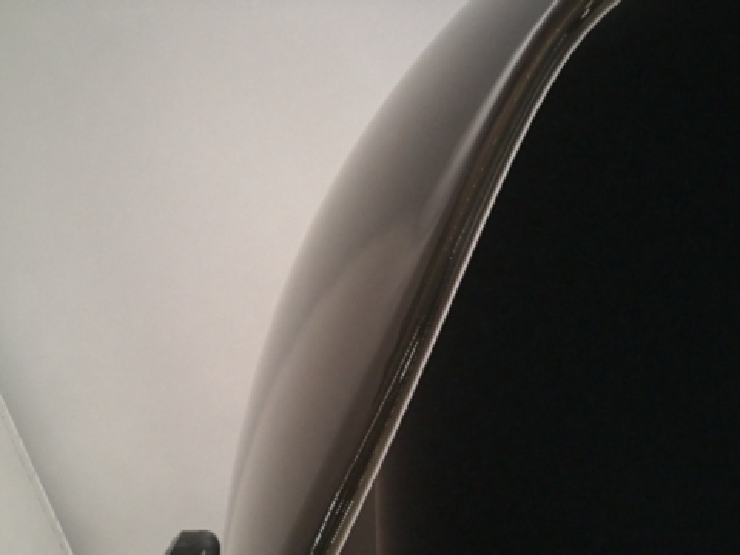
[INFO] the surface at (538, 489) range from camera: 11.1 centimetres
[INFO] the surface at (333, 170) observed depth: 65.4 centimetres
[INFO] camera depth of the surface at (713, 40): 12.0 centimetres
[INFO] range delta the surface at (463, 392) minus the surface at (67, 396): -67.9 centimetres
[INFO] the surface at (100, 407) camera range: 79.1 centimetres
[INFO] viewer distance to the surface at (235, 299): 71.0 centimetres
